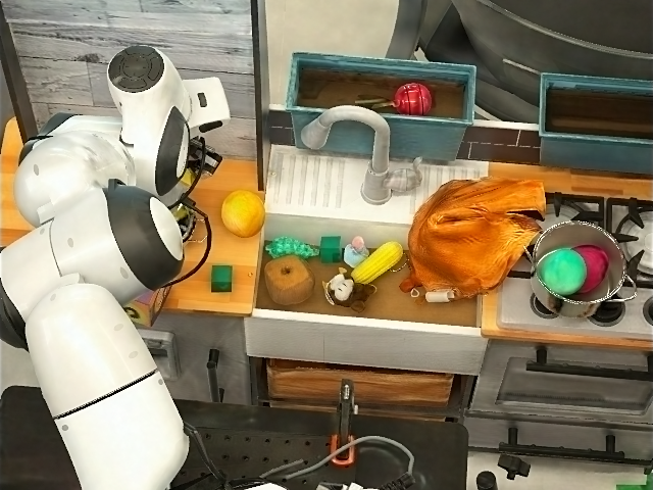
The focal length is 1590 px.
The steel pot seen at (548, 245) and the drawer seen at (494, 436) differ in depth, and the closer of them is the steel pot.
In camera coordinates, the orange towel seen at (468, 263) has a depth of 7.3 ft.
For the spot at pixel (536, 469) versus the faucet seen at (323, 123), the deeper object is the spot at pixel (536, 469).
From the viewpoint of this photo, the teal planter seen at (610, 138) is 7.2 ft away.
